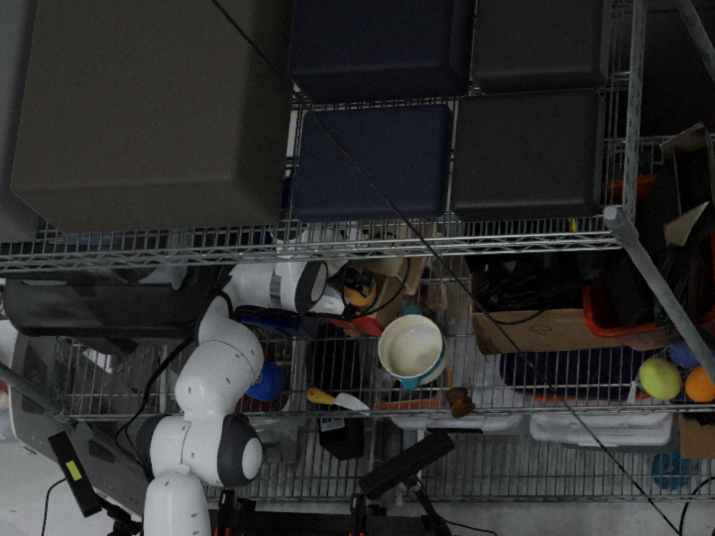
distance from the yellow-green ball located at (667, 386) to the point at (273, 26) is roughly one hundred five centimetres
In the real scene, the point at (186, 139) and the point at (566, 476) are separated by one hundred sixty-four centimetres, point to point.
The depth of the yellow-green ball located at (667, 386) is four hundred twenty-eight centimetres.
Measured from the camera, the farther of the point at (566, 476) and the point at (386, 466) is the point at (566, 476).
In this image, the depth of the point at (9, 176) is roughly three hundred seventy-nine centimetres.
